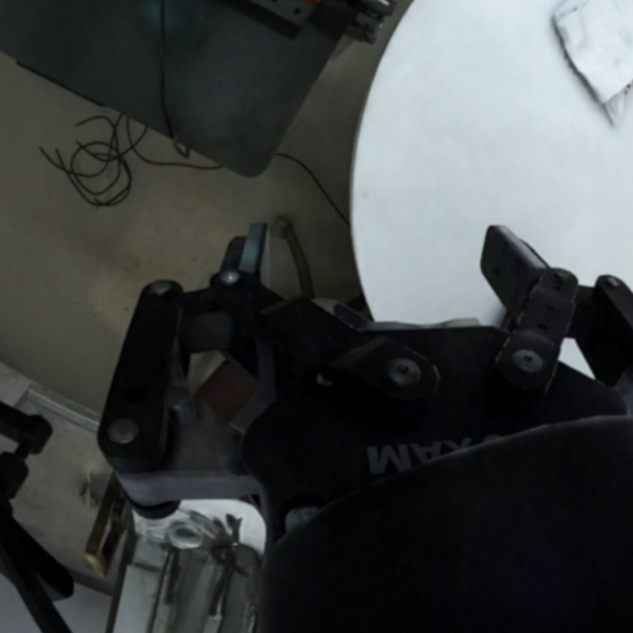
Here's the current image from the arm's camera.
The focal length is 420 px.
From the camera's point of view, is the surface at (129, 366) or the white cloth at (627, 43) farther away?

white cloth at (627, 43)

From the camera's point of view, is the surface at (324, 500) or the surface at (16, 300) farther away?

surface at (16, 300)

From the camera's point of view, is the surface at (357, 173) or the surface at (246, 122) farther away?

surface at (357, 173)

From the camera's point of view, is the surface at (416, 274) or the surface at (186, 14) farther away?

surface at (416, 274)

